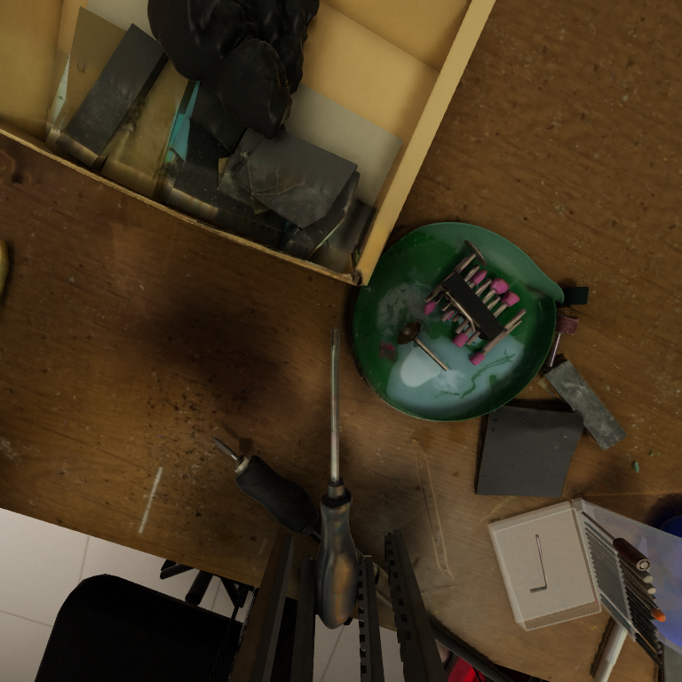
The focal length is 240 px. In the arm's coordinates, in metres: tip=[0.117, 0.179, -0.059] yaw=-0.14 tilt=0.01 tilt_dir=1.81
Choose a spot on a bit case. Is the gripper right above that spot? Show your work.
Bit case: at (628, 553)
Where the gripper would land: (339, 529)
Error right in the picture ≈ 0.177 m
Error up in the picture ≈ -0.048 m
Picture right, in the arm's axes = (cos(yaw), sin(yaw)) = (cos(-0.14), sin(-0.14)) = (0.990, -0.140)
Picture up, in the arm's axes = (-sin(yaw), cos(yaw)) = (0.140, 0.990)
Move = error right * picture right + error up * picture up = 0.177 * (0.990, -0.140) + (-0.048) * (0.140, 0.990) = (0.169, -0.072) m
New position = tip + move = (0.117, 0.179) + (0.169, -0.072) = (0.286, 0.107) m
Distance to move = sqrt(0.169^2 + (-0.072)^2) = 0.184 m
Lined up (within 0.02 m)? 0.184 >= 0.02, so no
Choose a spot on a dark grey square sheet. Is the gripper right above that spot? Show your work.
Dark grey square sheet: at (539, 457)
Where the gripper would land: (339, 529)
Error right in the picture ≈ 0.141 m
Error up in the picture ≈ -0.003 m
Picture right, in the arm's axes = (cos(yaw), sin(yaw)) = (cos(-0.14), sin(-0.14)) = (0.990, -0.140)
Picture up, in the arm's axes = (-sin(yaw), cos(yaw)) = (0.140, 0.990)
Move = error right * picture right + error up * picture up = 0.141 * (0.990, -0.140) + (-0.003) * (0.140, 0.990) = (0.139, -0.023) m
New position = tip + move = (0.117, 0.179) + (0.139, -0.023) = (0.256, 0.156) m
Distance to move = sqrt(0.139^2 + (-0.023)^2) = 0.141 m
Lined up (within 0.02 m)? 0.141 >= 0.02, so no
